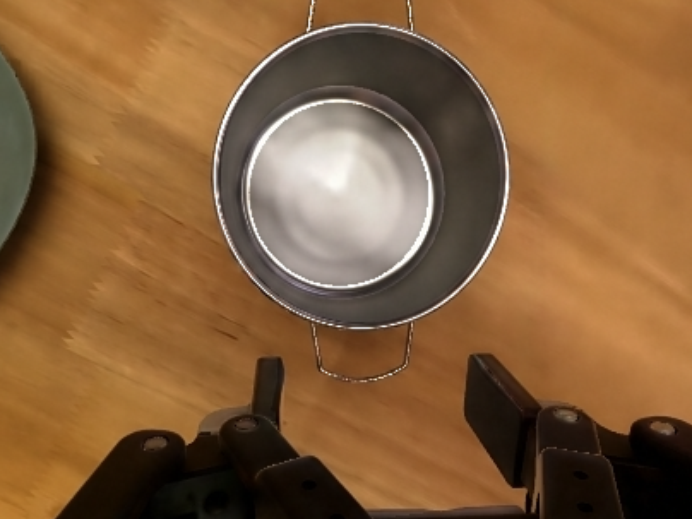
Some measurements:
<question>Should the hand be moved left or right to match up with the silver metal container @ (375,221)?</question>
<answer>right</answer>
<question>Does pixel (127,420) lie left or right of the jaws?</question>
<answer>left</answer>
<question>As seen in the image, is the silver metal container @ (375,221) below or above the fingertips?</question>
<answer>above</answer>
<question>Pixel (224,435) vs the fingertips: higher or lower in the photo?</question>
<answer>lower</answer>
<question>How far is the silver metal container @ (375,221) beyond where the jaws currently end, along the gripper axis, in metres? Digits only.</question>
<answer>0.085</answer>
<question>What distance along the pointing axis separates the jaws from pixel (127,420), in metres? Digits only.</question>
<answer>0.070</answer>
